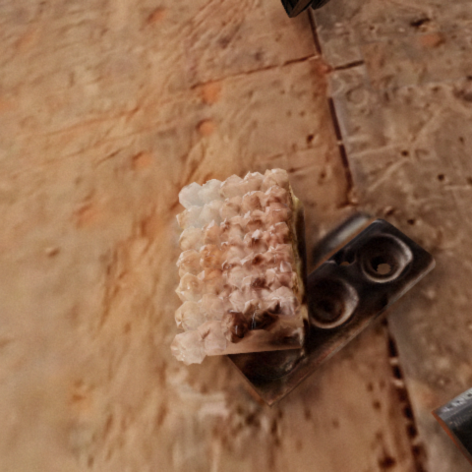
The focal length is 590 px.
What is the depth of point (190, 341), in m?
0.213
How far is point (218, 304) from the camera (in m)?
0.220
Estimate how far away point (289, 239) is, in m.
0.227
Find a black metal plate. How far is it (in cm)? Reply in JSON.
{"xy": [268, 375], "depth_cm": 22.7}
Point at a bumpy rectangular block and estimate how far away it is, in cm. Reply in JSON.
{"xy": [258, 234], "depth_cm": 23.3}
